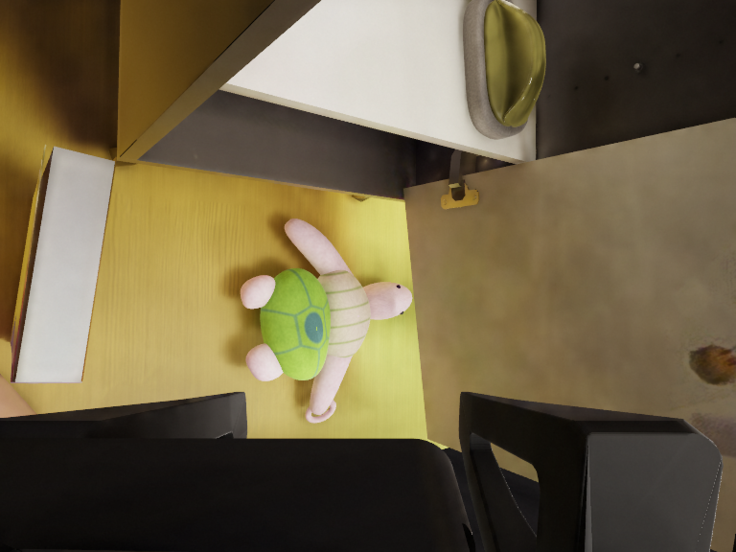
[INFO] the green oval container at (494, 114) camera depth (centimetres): 47.3
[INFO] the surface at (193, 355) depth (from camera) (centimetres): 65.2
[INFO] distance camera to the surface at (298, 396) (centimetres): 74.7
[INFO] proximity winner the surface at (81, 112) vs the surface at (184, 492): surface at (184, 492)
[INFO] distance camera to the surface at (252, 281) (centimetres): 63.6
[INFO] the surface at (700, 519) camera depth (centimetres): 7.2
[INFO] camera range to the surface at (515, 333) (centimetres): 56.9
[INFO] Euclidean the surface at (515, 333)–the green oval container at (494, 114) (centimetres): 24.8
